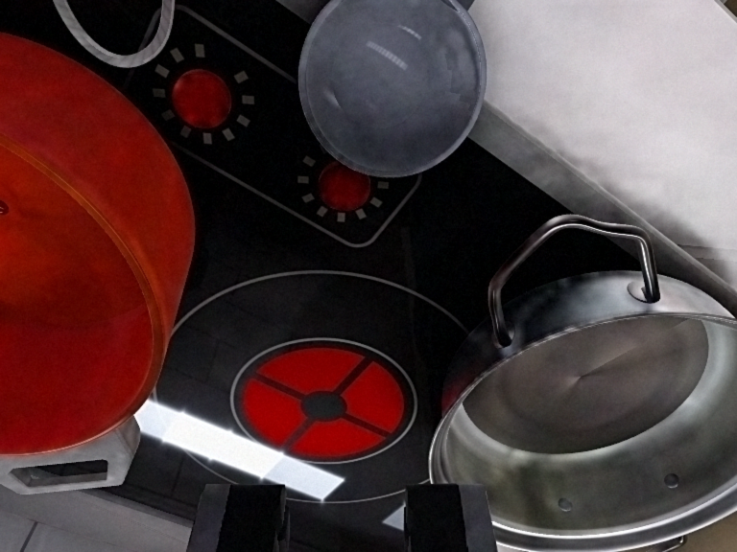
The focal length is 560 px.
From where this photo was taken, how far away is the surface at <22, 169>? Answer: 12.8 centimeters
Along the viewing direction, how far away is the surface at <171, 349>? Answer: 16.5 centimeters
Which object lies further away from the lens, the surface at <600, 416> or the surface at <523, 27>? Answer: The surface at <600, 416>
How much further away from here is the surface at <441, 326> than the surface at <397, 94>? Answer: 4.2 centimeters
